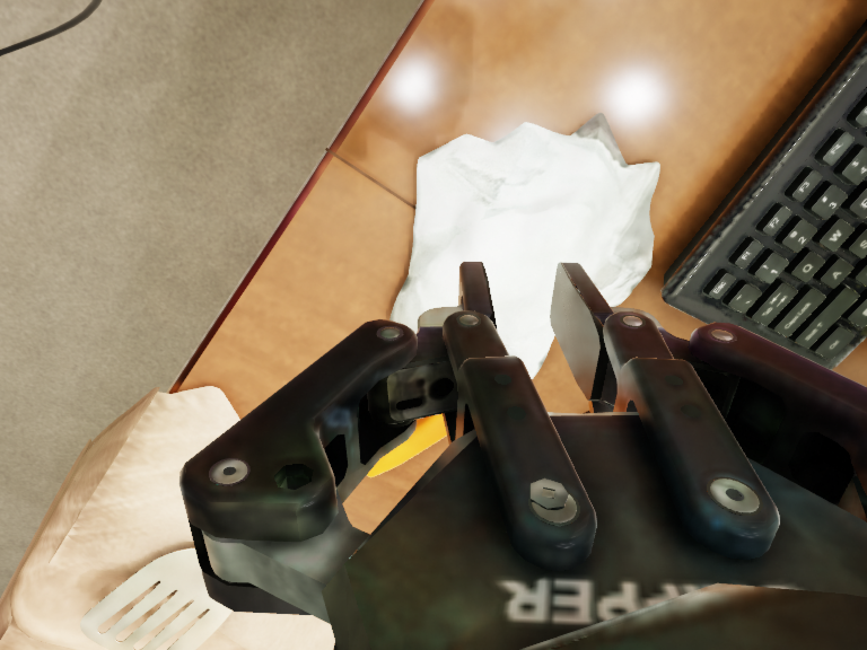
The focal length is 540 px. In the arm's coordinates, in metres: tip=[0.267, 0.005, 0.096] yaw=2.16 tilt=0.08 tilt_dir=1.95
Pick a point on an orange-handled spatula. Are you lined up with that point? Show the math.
Orange-handled spatula: at (185, 570)
Spot straight below the gripper: (467, 197)
Gap right in the picture ≈ -0.176 m
Gap up in the picture ≈ -0.245 m
Picture right, in the arm's axes = (cos(yaw), sin(yaw)) = (cos(2.16), sin(2.16)) = (-0.556, 0.831)
Picture up, in the arm's axes = (-sin(yaw), cos(yaw)) = (-0.831, -0.556)
Move = gap right × picture right + gap up × picture up = -0.176 × (-0.556, 0.831) + (-0.245) × (-0.831, -0.556) = (0.301, -0.010) m
Goal = tip + move = (0.267, 0.005) + (0.301, -0.010) = (0.568, -0.005) m
Distance to move = √(0.301² + (-0.010)²) = 0.301 m
Lined up (within 0.02 m)? 0.301 ≥ 0.02, so no
